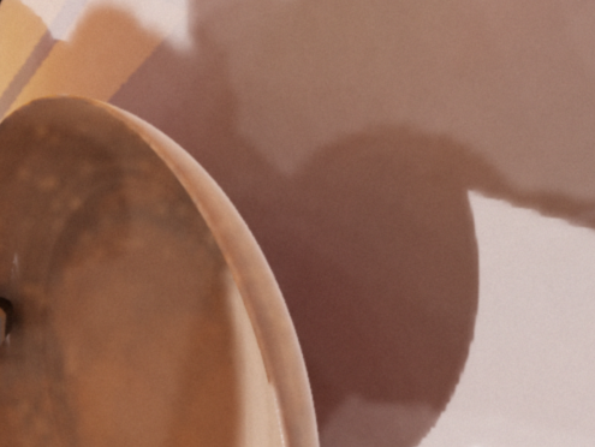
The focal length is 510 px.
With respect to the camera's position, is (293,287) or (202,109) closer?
(293,287)

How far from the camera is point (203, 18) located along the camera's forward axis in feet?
0.84

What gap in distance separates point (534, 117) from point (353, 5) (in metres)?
0.09

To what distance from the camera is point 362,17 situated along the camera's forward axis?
0.20 metres

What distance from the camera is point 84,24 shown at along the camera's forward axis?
12.91 inches

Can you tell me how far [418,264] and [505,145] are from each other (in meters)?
0.05

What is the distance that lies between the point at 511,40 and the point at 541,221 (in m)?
0.06

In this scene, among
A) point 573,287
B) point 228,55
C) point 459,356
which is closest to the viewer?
point 573,287

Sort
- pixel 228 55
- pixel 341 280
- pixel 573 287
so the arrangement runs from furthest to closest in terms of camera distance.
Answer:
pixel 228 55, pixel 341 280, pixel 573 287

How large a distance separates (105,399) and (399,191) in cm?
13.6

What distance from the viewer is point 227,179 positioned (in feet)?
0.82

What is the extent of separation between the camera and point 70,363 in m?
0.21

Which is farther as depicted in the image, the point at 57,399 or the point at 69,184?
the point at 57,399

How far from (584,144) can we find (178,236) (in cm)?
12.6

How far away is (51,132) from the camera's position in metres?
0.18

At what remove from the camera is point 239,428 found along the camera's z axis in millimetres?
148

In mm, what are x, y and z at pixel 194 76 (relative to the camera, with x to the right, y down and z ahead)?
(-52, -74, 262)

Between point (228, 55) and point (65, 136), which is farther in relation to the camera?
point (228, 55)

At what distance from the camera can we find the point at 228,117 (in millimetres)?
247

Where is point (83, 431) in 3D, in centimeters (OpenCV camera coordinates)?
(-8.6, 8.4, 21.0)

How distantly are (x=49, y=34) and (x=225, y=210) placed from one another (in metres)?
0.31

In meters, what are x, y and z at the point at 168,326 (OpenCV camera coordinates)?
(-0.041, 0.033, 0.168)

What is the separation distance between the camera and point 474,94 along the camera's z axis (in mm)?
169
